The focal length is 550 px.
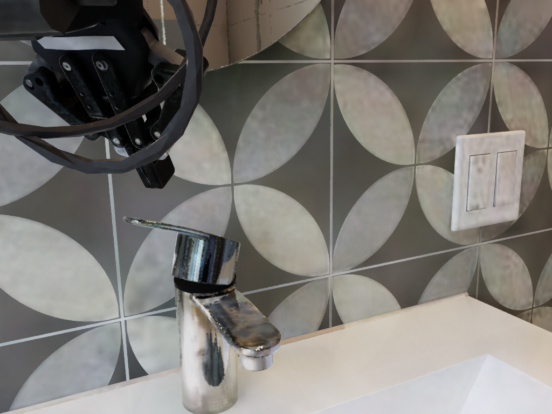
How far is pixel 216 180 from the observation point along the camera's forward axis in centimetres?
51.3

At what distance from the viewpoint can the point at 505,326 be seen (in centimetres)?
61.3

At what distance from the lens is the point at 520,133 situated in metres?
0.681

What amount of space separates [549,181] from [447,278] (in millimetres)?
202

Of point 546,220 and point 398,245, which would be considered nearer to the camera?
point 398,245

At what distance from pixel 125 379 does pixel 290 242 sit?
20.4 cm

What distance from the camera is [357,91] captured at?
566 mm

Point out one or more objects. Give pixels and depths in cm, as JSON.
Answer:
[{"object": "faucet handle", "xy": [216, 268], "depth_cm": 43.0}, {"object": "chrome tap", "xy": [225, 334], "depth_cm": 37.6}]

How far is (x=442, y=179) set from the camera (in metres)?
0.646

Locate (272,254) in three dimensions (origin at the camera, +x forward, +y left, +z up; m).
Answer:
(0.557, 0.004, -0.048)

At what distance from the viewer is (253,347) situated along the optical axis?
0.360 m

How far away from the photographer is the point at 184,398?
470 mm

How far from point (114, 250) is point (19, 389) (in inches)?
5.52

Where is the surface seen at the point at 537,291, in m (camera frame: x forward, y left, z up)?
(0.771, -0.365, -0.118)

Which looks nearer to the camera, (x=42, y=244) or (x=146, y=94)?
(x=146, y=94)

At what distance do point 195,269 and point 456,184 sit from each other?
1.191 ft

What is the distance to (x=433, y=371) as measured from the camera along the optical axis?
0.524 m

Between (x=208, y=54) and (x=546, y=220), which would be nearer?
(x=208, y=54)
